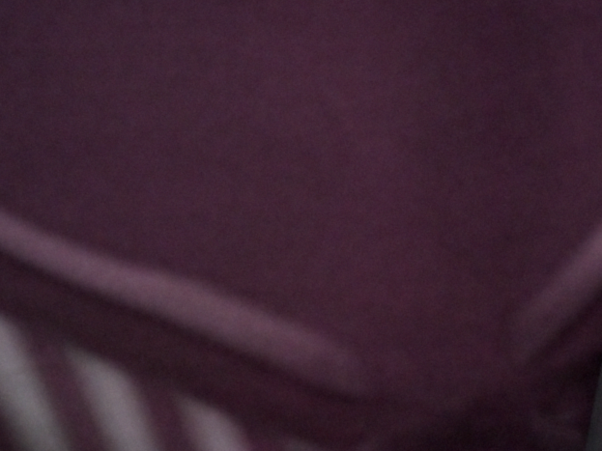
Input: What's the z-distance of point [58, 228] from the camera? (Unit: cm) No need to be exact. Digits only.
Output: 8
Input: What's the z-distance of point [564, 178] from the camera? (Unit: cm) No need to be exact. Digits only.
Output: 8
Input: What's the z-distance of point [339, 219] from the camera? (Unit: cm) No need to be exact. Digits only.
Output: 8
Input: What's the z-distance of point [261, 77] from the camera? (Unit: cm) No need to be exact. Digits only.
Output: 8
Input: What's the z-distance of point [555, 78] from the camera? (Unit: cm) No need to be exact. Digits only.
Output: 8
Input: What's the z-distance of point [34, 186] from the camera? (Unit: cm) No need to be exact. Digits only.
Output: 8
